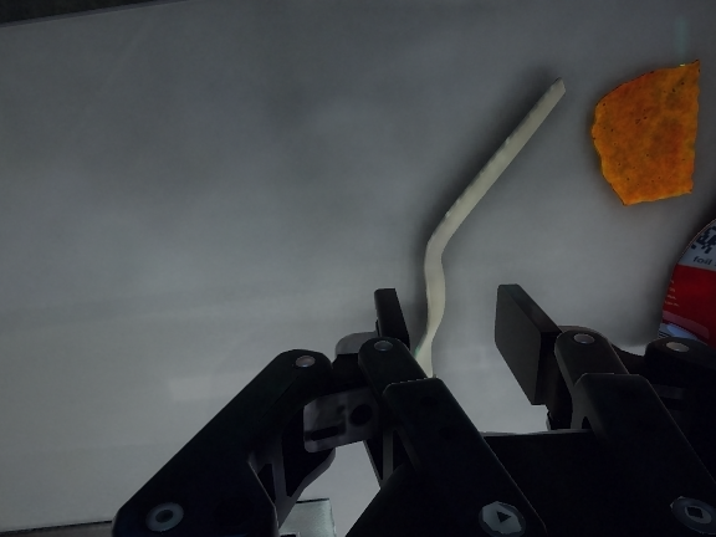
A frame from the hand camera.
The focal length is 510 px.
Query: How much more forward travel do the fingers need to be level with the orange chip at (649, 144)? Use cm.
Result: The remaining forward travel before the fingers are even with the orange chip at (649, 144) is 2.2 cm.
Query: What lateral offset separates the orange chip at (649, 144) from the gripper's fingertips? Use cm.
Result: In the left-right direction, the orange chip at (649, 144) is displaced from the claw by 7.0 cm right.
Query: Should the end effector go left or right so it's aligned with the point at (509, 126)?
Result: In this image, the point at (509, 126) sits on the gripper's right.
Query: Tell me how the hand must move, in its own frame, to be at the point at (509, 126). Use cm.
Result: Measured from the fingertips in gripper coordinates, the point at (509, 126) lies 2.3 cm right, 5.8 cm up and 2.5 cm forward.
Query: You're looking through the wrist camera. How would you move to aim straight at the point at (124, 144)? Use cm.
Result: The horizontal and vertical correction to target the point at (124, 144) is 10.8 cm left and 5.1 cm up.
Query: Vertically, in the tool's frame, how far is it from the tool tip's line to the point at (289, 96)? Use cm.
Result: Relative to where the jaws point in the wrist view, the point at (289, 96) is 6.7 cm up.
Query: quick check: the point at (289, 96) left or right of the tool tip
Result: Relative to the gripper, the point at (289, 96) is on the left.
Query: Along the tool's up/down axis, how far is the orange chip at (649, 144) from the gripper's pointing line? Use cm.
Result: To bring the jaws onto the orange chip at (649, 144) vertically in the wrist view, the gripper should travel 5.2 cm up.
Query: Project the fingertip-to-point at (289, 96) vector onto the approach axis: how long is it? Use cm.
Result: The gripper's remaining advance to be level with the point at (289, 96) is 2.6 cm.
